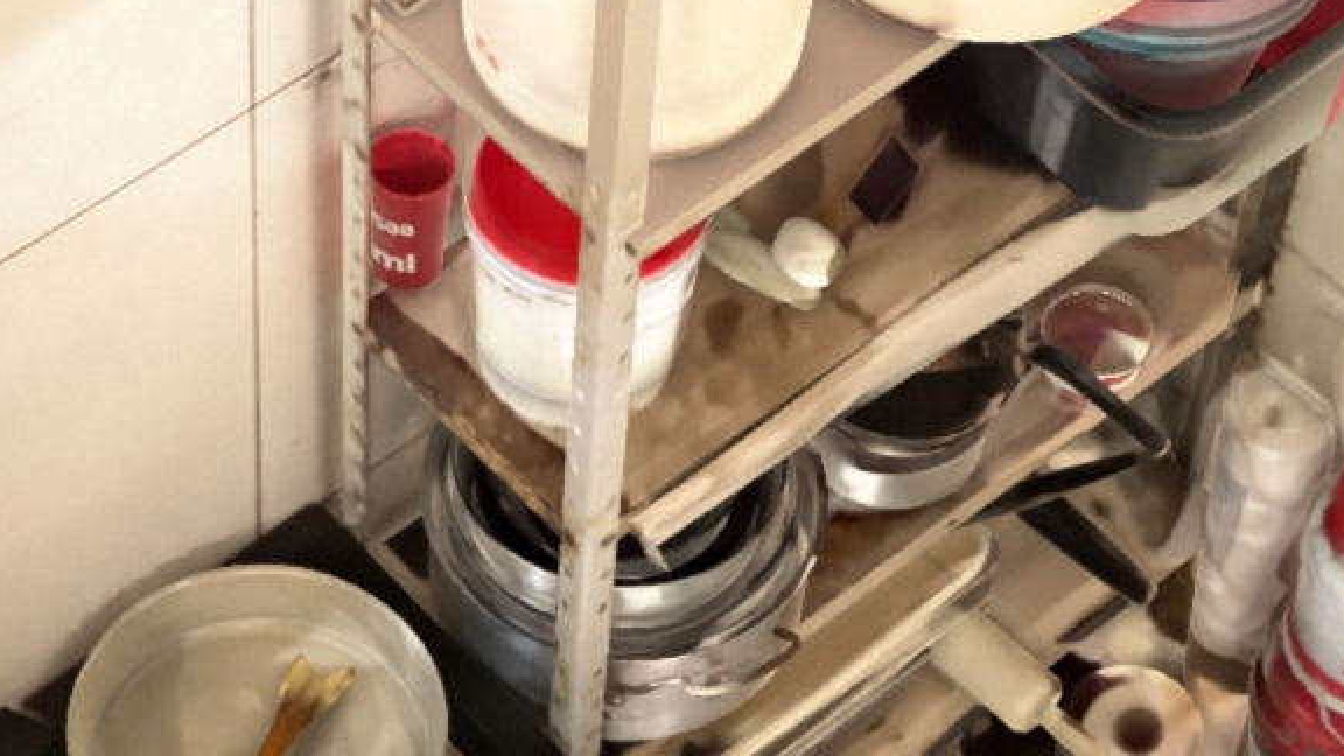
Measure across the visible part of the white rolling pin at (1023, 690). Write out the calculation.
Physical size: about 6.1 cm
Edges: (1000, 718), (1044, 667)
Size in pixels = sqrt((1044 - 1000)^2 + (718 - 667)^2) = 67 px
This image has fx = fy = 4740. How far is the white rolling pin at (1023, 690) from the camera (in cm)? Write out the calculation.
Distance = focal length * physical size / size in pixels = 4740 * 6.1 / 67 = 431.6 cm
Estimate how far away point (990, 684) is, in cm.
428.5
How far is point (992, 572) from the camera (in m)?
4.345
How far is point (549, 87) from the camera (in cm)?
331.4
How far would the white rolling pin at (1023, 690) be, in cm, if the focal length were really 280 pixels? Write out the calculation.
Distance = focal length * physical size / size in pixels = 280 * 6.1 / 67 = 25.5 cm
